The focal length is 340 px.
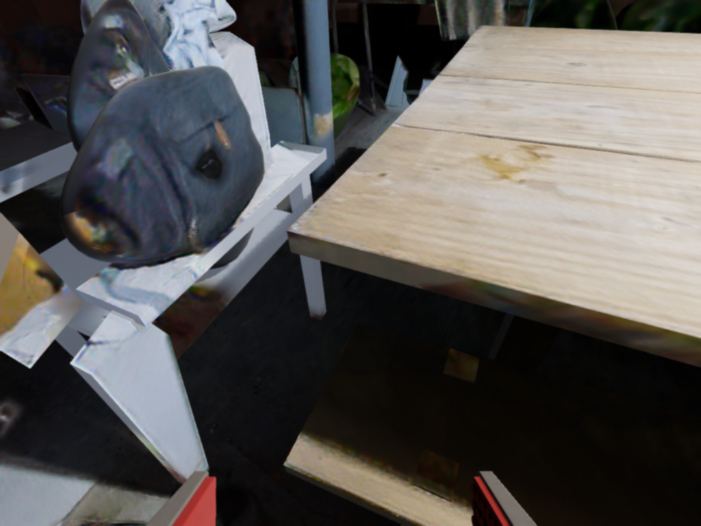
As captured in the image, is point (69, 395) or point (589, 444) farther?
point (69, 395)

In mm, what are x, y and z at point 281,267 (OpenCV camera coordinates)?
(-270, 17, 1352)

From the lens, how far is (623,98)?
0.545 meters

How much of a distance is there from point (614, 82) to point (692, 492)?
2.053 feet

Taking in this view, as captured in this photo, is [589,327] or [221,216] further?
[221,216]

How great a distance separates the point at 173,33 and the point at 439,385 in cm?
71.6

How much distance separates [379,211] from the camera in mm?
335

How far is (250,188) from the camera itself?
23.96 inches

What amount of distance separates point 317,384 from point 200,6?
0.900 meters

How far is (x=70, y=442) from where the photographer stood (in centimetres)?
88.5

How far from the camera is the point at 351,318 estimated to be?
3.792ft

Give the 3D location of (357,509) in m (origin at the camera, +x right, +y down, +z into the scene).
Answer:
(0.016, 0.545, 0.760)

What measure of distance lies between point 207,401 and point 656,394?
3.970 ft

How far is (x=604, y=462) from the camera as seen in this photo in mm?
444

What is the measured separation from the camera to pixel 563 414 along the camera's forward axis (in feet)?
1.617

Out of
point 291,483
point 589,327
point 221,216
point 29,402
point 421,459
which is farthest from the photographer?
point 29,402

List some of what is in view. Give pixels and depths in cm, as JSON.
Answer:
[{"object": "backpack", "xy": [142, 196], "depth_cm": 41.8}]

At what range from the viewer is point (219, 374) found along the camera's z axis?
101.4 centimetres
